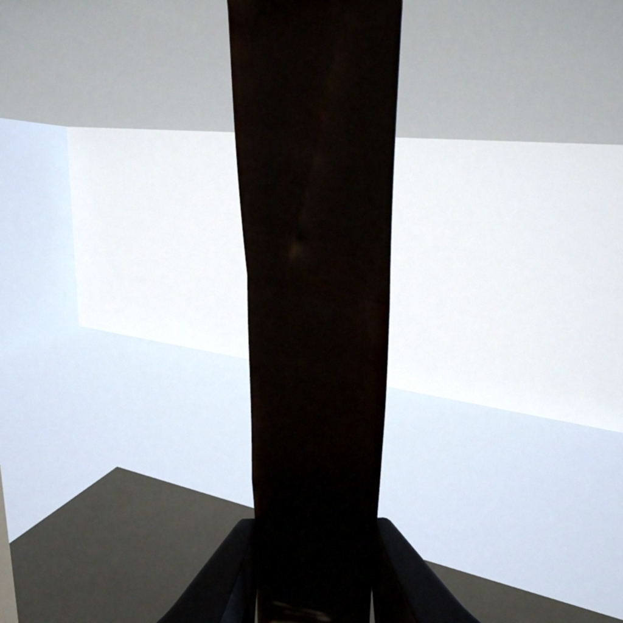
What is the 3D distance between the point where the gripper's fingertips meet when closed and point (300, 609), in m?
0.016

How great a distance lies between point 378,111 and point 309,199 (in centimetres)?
1.6

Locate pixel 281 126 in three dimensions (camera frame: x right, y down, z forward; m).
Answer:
(-0.004, -0.026, 0.072)

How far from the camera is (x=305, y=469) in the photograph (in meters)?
0.093

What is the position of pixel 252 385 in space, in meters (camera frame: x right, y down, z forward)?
(-0.010, 0.013, 0.087)

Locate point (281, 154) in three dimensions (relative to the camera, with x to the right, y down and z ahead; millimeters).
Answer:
(-4, -23, 73)

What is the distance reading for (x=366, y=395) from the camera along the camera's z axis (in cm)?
8.8

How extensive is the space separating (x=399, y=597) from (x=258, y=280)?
5.1 centimetres

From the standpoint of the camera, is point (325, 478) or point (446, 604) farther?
point (325, 478)

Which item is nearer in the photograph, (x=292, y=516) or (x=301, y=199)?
(x=301, y=199)

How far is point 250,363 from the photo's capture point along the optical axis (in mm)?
86

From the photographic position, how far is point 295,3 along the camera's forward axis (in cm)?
6.7

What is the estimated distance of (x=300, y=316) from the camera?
82mm

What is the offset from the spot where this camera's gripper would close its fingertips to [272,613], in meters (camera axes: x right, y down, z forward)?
(-0.009, 0.016, 0.003)

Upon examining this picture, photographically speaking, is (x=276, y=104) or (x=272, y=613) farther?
(x=272, y=613)

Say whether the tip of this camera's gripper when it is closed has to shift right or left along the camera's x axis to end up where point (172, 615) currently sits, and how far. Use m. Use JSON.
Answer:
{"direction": "left", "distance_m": 0.019}

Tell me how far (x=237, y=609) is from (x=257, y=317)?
0.146 ft

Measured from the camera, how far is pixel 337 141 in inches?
2.87

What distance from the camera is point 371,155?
0.241 ft

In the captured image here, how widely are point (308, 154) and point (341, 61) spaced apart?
0.042 feet

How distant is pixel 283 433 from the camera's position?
0.090 metres

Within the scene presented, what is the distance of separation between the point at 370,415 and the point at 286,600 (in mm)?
47

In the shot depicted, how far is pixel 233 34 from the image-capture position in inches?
2.68

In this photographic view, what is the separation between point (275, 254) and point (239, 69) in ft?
0.086
